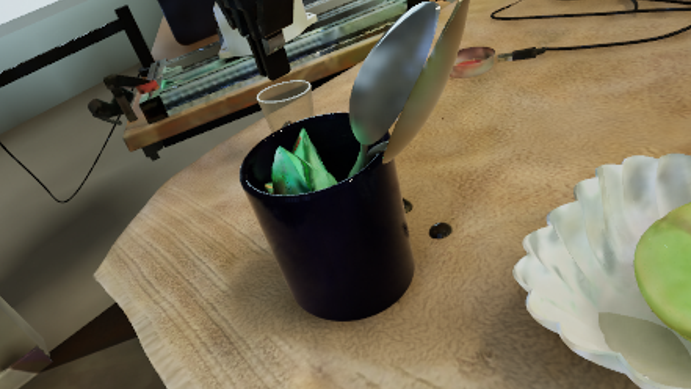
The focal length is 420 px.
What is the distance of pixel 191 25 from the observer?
1022 mm

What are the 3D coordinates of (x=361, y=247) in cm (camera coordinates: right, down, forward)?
(0.5, 2.6, 21.8)

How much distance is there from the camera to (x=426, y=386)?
0.210 meters

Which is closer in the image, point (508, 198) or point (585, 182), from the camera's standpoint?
point (585, 182)

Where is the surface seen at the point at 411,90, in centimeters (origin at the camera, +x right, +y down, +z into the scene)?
(1.7, -3.0, 12.9)

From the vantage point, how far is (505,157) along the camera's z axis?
342mm

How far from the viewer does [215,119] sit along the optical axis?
732 mm

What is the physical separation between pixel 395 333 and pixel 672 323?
4.46 inches

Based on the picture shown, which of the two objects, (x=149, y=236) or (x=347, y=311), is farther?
(x=149, y=236)

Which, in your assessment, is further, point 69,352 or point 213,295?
point 69,352

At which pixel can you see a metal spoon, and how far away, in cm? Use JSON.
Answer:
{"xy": [392, 88], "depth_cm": 13.3}

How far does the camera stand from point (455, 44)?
12.7 cm

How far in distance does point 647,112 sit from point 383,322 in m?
0.255

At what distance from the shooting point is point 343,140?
26.2 centimetres

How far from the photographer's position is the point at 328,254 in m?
0.216

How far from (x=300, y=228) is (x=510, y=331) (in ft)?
0.378

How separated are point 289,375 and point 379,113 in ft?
0.520

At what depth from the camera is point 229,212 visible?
14.24 inches
